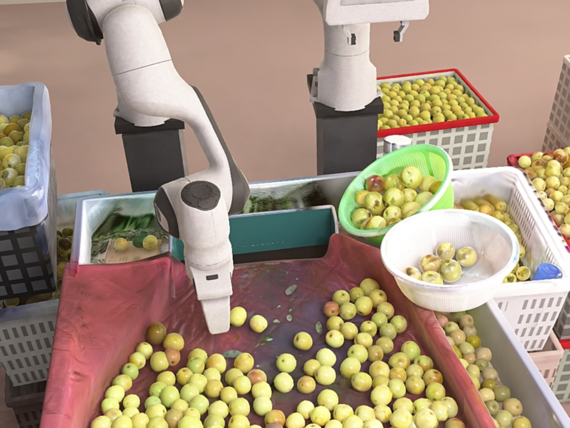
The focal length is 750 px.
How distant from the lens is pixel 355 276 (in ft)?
5.272

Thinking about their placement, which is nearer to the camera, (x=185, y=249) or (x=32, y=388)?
(x=185, y=249)

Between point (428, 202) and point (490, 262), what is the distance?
17.3cm

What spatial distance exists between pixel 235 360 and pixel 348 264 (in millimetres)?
372

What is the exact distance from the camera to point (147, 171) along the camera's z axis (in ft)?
6.271

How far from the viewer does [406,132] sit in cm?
242.0

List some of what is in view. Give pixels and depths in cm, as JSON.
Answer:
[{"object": "plum", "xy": [363, 378], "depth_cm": 131.3}]

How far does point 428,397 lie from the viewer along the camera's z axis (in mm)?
1274

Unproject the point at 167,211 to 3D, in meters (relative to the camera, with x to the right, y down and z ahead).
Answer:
(-0.210, -0.004, 1.338)

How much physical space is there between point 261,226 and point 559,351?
2.799ft

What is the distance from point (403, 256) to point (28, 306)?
88.0cm

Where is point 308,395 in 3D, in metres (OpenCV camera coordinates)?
(0.041, 0.323, 1.331)

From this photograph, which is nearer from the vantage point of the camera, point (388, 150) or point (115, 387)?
point (115, 387)

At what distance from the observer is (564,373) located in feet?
7.043

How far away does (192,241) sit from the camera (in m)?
1.307

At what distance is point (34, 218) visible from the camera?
5.307ft

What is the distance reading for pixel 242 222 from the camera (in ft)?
5.571
